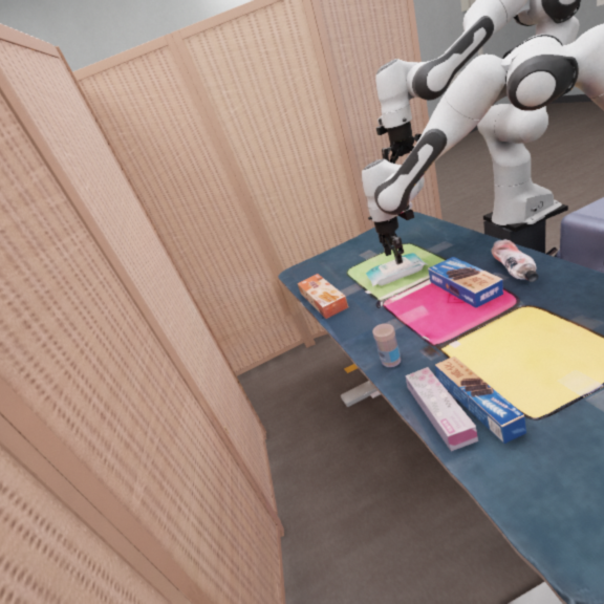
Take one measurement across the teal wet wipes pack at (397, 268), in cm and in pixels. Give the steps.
Physical size ≈ 19.0 cm
Opposite edges: (369, 279), (421, 259)
Apparent size = √((421 - 369)² + (279 - 259)²) = 56 px
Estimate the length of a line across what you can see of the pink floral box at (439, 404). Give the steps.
Physical size ≈ 19.3 cm
Opposite edges: (417, 371), (467, 445)
Apparent size = √((467 - 417)² + (445 - 371)²) = 89 px
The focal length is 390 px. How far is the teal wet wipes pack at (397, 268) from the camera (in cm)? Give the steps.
Depth = focal length × physical size / apparent size = 390 × 19.0 / 56 = 132.3 cm
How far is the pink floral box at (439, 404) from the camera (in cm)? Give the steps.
Depth = focal length × physical size / apparent size = 390 × 19.3 / 89 = 84.6 cm
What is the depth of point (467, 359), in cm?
94.4
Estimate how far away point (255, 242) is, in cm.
200.9
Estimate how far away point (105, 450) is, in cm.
64.6
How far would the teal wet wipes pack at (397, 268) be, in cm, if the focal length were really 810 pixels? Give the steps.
Depth = focal length × physical size / apparent size = 810 × 19.0 / 56 = 274.8 cm
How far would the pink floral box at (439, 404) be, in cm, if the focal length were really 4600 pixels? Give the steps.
Depth = focal length × physical size / apparent size = 4600 × 19.3 / 89 = 997.5 cm
